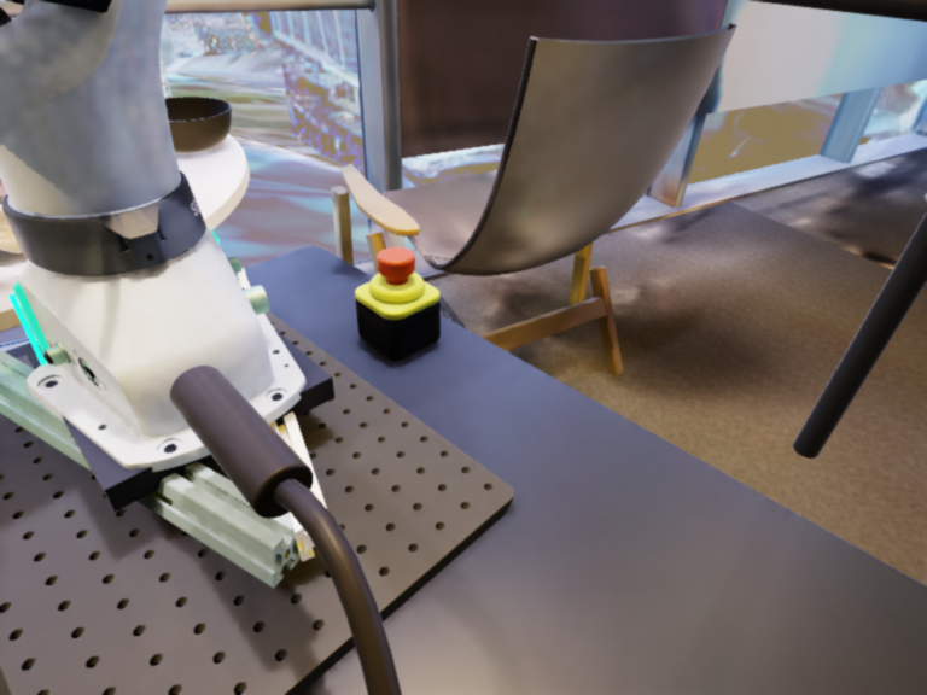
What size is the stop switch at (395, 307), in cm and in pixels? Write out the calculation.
Actual size ≈ 9.1 cm
Endpoints: (377, 272), (418, 350)
Apparent size = √((418 − 377)² + (350 − 272)²) = 88 px
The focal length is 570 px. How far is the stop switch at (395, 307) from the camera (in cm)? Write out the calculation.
Distance = focal length × actual size / apparent size = 570 × 9.1 / 88 = 58.9 cm
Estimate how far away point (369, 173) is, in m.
2.028
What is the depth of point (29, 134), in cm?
33.8
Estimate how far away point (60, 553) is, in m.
0.392
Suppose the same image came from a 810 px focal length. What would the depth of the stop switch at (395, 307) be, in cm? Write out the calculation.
Distance = focal length × actual size / apparent size = 810 × 9.1 / 88 = 83.8 cm
